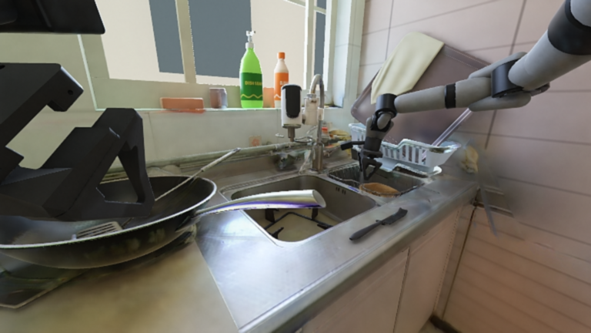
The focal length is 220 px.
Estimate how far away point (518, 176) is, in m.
0.725
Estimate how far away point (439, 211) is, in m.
0.612
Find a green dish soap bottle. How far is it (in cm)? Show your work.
Pixel: (249, 99)
Opposite edges: (249, 47), (252, 108)
Size in pixels = sqrt((252 - 249)**2 + (108 - 47)**2) = 61 px
Actual size ~ 21.6 cm
Distance = focal length * actual size / size in pixels = 220 * 21.6 / 61 = 77.9 cm
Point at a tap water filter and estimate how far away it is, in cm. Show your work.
Pixel: (289, 113)
Opposite edges: (281, 113), (323, 111)
Size in pixels = sqrt((323 - 281)**2 + (113 - 111)**2) = 42 px
Actual size ~ 12.9 cm
Distance = focal length * actual size / size in pixels = 220 * 12.9 / 42 = 67.6 cm
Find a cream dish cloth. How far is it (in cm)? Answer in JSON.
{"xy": [403, 77], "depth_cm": 88.1}
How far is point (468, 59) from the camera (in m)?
0.768
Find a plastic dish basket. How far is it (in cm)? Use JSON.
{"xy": [387, 162], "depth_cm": 95.1}
